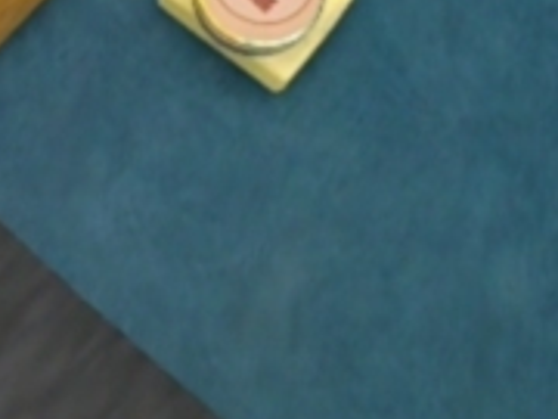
Tell me the distance from the camera to pixel [172, 392]. Answer: The depth of pixel [172, 392] is 127.4cm.
Give me the range from the camera to pixel [66, 321]. Answer: Pixel [66, 321] appears at a camera distance of 126.3cm.
Estimate the camera's range to pixel [261, 10]. Answer: As far as I can tell, pixel [261, 10] is 57.2cm from the camera.
If I'm looking through this camera, how far away is pixel [271, 69]? Answer: The z-distance from the camera to pixel [271, 69] is 59.1cm.
Pixel [274, 54] is how far from pixel [66, 321]? Answer: Pixel [66, 321] and pixel [274, 54] sit about 76.1cm from each other.
Pixel [261, 10] and pixel [271, 69]: distance? Answer: A string stretched from pixel [261, 10] to pixel [271, 69] would measure 3.7cm.
